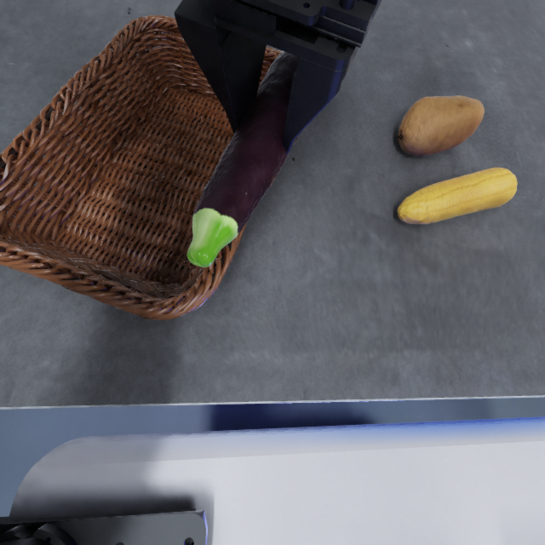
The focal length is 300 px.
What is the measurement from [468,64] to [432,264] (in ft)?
1.14

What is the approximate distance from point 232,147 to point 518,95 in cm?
47.3

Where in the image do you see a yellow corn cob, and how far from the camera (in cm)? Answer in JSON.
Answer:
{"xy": [419, 211], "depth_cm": 28.8}

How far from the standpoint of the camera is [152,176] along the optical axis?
0.951 feet

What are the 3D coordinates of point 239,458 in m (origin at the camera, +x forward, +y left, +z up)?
(0.220, 0.024, -0.136)

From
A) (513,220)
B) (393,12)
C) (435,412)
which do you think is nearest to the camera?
(513,220)

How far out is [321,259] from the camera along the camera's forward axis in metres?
0.29

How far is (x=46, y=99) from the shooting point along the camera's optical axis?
334 mm

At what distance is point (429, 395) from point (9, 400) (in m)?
0.33

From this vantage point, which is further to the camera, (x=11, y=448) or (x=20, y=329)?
(x=11, y=448)

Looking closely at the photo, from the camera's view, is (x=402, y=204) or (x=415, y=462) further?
(x=402, y=204)

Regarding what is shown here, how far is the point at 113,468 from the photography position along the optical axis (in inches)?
8.26

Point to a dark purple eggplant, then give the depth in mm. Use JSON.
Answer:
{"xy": [261, 159], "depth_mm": 172}

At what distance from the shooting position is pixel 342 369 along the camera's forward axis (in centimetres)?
25.3

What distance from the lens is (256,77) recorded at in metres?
0.18

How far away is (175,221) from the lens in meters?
0.28

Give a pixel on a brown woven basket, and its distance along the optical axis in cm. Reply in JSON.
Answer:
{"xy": [117, 150], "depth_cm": 30.3}

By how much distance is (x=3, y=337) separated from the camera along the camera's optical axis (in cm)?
23.6

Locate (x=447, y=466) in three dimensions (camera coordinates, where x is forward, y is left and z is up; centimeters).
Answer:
(23.0, -13.4, -14.8)

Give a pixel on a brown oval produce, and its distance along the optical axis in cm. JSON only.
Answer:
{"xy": [434, 121], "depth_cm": 31.2}

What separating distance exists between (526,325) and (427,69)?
1.191 ft
